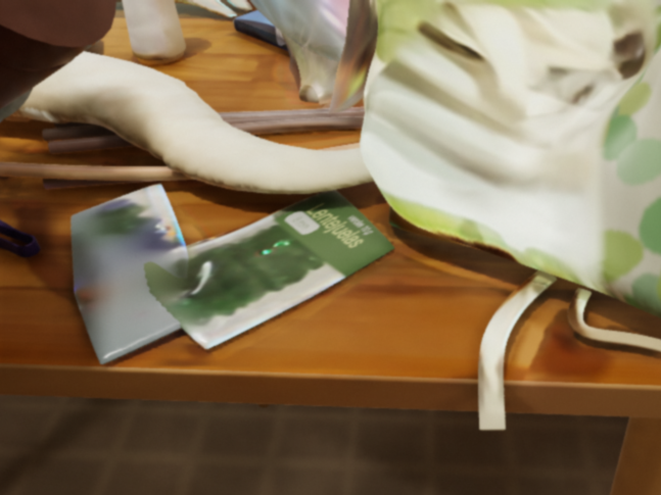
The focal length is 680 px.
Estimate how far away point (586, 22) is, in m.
0.415
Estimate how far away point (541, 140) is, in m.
0.391
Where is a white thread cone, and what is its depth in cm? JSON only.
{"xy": [156, 44], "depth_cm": 60.8}
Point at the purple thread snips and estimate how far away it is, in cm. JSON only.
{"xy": [26, 251], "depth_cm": 40.8}
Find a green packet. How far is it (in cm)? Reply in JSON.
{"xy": [299, 241], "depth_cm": 41.6}
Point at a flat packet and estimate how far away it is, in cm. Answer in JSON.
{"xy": [151, 219], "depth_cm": 42.8}
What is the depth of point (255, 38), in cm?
66.4
